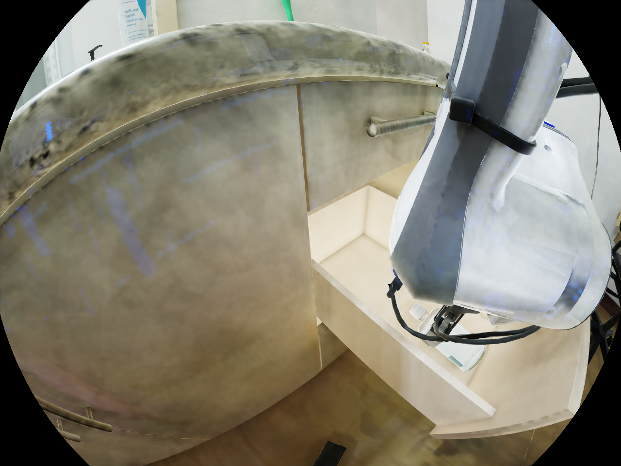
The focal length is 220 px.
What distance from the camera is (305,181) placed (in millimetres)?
189

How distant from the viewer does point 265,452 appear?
0.44 meters

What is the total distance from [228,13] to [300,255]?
0.70 metres

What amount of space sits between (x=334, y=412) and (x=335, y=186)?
0.70m

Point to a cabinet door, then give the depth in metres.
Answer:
[164, 290], 0.142 metres

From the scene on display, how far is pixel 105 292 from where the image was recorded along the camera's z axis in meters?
0.11

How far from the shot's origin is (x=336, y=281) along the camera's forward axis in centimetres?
29.0

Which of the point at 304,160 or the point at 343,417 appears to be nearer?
the point at 304,160

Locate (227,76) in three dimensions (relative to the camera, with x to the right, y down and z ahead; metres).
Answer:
(-0.039, -0.073, 0.081)

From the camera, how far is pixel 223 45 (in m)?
0.07

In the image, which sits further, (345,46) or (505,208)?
(345,46)

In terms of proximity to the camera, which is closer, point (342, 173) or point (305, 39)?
point (305, 39)

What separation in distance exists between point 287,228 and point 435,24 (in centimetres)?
163.9

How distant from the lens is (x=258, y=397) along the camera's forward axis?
1.307 feet

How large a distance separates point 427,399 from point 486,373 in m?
0.12

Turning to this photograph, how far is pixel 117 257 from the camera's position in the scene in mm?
106

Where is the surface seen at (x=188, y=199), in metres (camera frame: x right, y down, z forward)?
(-0.078, -0.022, 0.126)

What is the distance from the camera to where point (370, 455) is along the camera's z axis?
41.2cm
